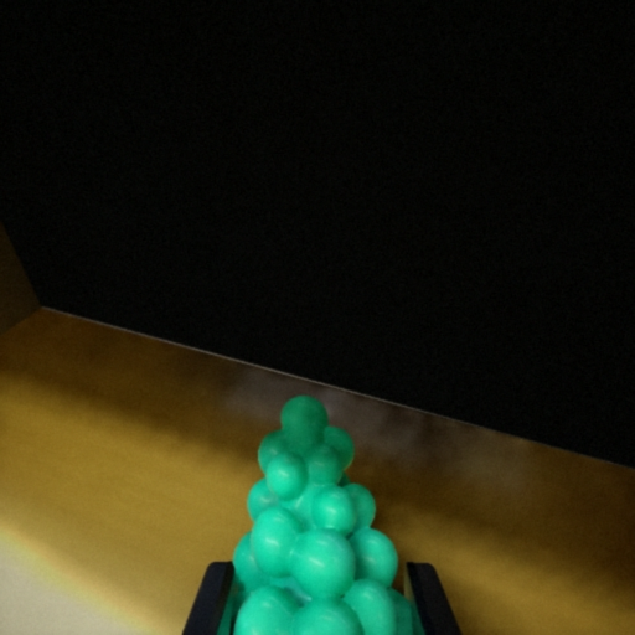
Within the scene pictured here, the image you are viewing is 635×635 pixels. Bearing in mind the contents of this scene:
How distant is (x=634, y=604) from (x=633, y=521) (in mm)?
26

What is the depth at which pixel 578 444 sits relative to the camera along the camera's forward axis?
0.163 meters

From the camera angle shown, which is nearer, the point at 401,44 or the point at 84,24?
the point at 401,44

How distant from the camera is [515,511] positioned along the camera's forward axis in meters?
0.149

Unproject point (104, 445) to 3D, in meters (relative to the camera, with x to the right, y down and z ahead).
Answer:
(-0.078, 0.047, 0.173)

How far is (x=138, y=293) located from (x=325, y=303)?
91mm

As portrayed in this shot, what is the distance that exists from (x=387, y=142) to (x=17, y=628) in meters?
0.165

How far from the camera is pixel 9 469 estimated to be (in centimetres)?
16.6

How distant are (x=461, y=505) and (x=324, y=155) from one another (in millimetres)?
117

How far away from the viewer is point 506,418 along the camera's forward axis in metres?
0.169

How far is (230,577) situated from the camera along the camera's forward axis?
0.325ft

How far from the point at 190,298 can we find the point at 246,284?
31 mm

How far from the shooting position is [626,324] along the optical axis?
0.132 metres

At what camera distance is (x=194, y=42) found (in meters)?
0.133

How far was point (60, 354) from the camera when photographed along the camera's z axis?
215mm

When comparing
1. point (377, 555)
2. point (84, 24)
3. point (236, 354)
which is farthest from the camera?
point (236, 354)

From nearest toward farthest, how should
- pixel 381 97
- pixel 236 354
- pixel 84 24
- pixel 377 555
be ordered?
pixel 377 555, pixel 381 97, pixel 84 24, pixel 236 354

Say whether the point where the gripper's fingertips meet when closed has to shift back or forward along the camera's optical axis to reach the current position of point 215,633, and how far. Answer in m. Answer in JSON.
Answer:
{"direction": "back", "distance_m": 0.026}

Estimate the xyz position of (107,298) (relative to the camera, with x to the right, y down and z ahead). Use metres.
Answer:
(-0.098, -0.009, 0.219)

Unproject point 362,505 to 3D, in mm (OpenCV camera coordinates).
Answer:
(10, 43, 107)

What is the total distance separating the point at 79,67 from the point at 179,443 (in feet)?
0.431

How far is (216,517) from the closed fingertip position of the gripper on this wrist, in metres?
0.052

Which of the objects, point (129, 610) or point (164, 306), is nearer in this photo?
point (129, 610)

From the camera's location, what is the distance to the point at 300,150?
13.9 centimetres

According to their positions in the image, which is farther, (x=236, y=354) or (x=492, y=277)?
(x=236, y=354)

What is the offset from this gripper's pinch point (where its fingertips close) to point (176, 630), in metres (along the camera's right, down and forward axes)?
(-0.038, 0.017, 0.015)

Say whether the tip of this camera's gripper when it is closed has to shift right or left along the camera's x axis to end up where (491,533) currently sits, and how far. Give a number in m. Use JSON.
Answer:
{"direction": "right", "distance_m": 0.053}
